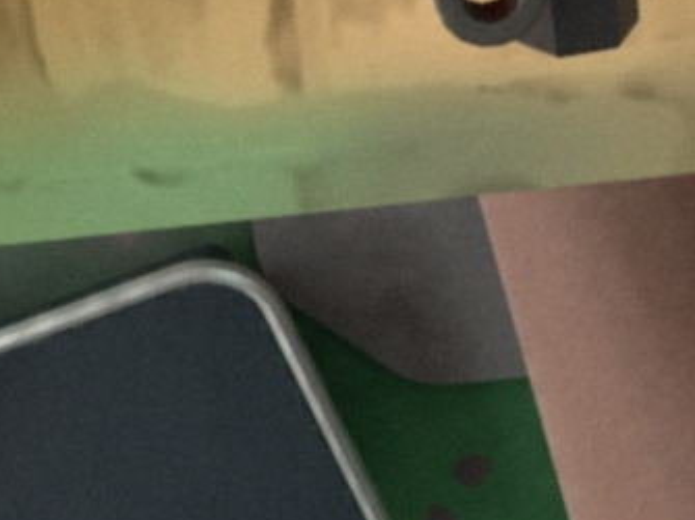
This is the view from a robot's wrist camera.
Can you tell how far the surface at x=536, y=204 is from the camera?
Roughly 76.6 cm from the viewpoint.
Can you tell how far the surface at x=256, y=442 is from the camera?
Roughly 116.5 cm from the viewpoint.
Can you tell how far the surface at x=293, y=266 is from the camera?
Roughly 107.5 cm from the viewpoint.
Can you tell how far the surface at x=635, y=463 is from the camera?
Roughly 57.7 cm from the viewpoint.
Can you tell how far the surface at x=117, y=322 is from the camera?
Roughly 110.3 cm from the viewpoint.
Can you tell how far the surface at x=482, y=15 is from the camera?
Roughly 13.7 cm from the viewpoint.
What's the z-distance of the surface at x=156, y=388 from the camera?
Roughly 113.5 cm.
